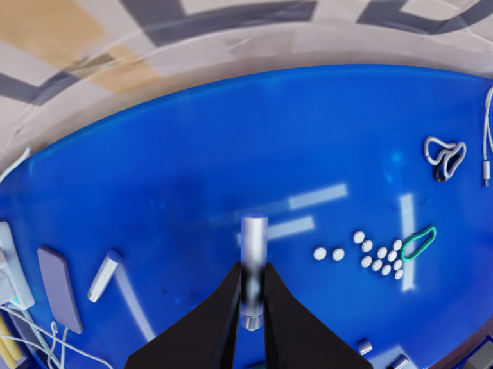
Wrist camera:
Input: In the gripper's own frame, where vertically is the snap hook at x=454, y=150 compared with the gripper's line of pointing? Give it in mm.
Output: up: 62mm
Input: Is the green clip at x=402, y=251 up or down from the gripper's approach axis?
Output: down
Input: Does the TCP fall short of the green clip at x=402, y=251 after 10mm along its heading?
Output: yes
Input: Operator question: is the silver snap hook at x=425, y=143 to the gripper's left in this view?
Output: no
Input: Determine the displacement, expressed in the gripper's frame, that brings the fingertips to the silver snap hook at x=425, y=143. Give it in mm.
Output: right: 139mm; up: 62mm; forward: 58mm
